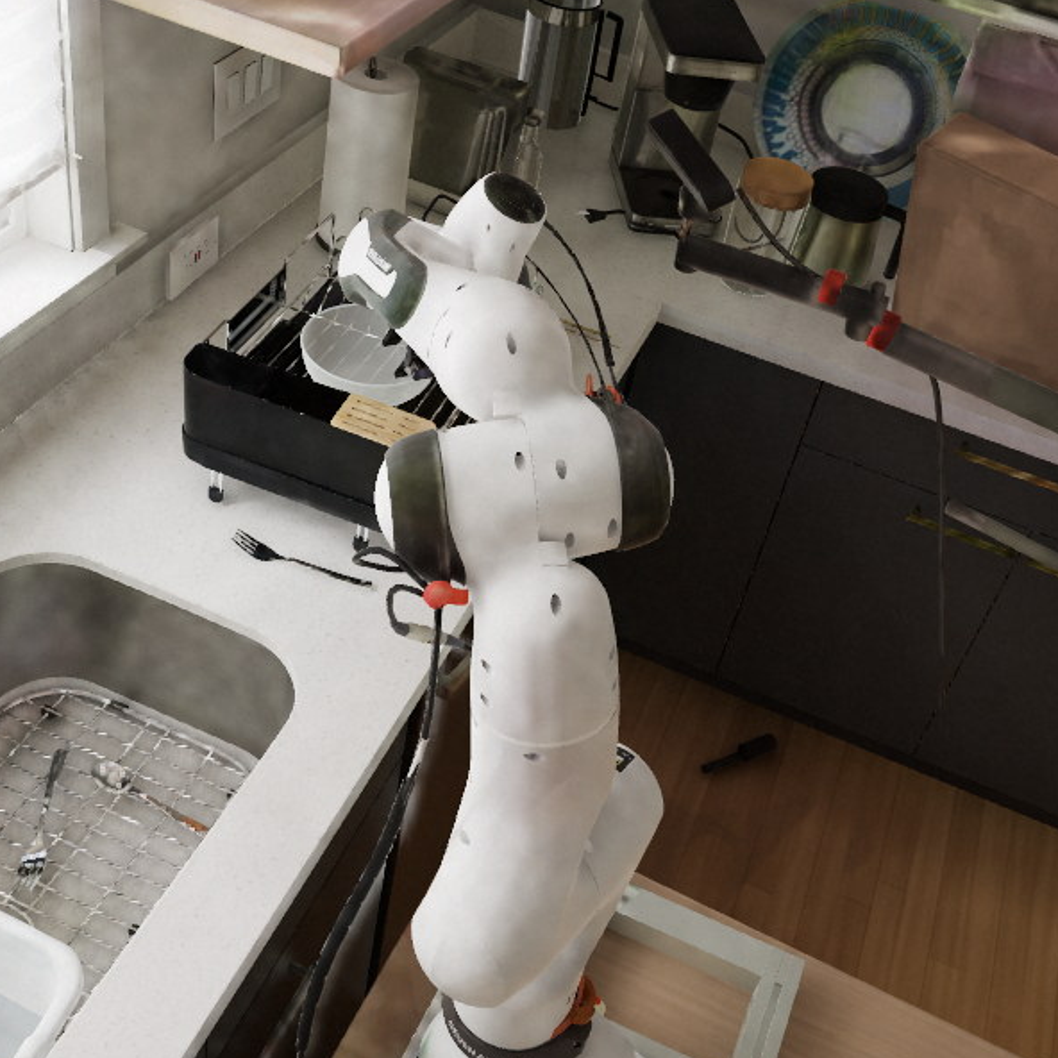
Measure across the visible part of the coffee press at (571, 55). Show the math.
Real span ~ 17.9 cm
Endpoints: (520, 50), (616, 61)
Span in pixels = sqrt((616 - 520)**2 + (61 - 50)**2) = 97 px
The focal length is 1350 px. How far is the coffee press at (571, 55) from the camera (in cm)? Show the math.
Depth = focal length * real span / span in pixels = 1350 * 17.9 / 97 = 249.1 cm
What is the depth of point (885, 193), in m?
2.247
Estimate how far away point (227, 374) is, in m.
1.602
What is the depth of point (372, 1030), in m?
1.364
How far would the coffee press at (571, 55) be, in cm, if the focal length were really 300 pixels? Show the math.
Depth = focal length * real span / span in pixels = 300 * 17.9 / 97 = 55.4 cm
